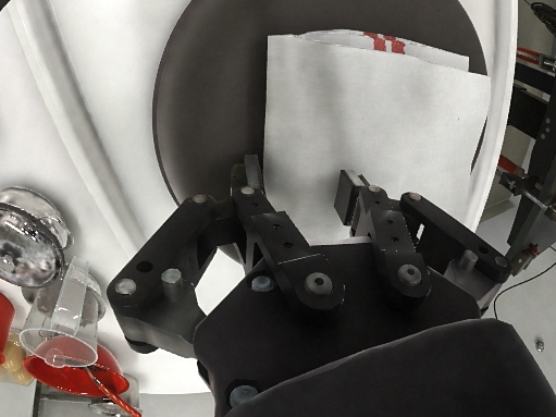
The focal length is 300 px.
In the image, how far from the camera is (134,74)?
178mm

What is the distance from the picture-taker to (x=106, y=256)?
0.27 meters

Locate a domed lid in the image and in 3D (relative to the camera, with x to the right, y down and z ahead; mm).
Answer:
[9,253], at (-217, 45, 177)

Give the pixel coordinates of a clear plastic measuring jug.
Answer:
[72, 317]

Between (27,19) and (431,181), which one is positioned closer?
(27,19)

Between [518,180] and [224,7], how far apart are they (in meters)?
0.50

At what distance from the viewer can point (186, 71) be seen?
0.487ft

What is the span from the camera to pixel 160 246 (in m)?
0.09

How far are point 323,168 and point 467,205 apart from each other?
1.221 feet

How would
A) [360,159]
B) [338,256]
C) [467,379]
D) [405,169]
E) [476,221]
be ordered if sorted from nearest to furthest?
[467,379] → [338,256] → [360,159] → [405,169] → [476,221]

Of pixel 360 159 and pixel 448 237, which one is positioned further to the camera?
pixel 360 159

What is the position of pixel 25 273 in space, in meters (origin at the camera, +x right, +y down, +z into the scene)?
(-0.214, 0.065, 0.193)

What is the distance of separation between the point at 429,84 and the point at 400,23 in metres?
0.04

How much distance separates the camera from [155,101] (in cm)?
18.3

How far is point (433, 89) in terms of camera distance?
0.487 feet

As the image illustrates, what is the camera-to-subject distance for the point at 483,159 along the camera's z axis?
342 mm

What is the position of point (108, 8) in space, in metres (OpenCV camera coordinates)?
(-0.108, -0.131, 0.144)

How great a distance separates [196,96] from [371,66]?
0.09 metres

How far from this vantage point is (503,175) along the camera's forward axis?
15.91 inches
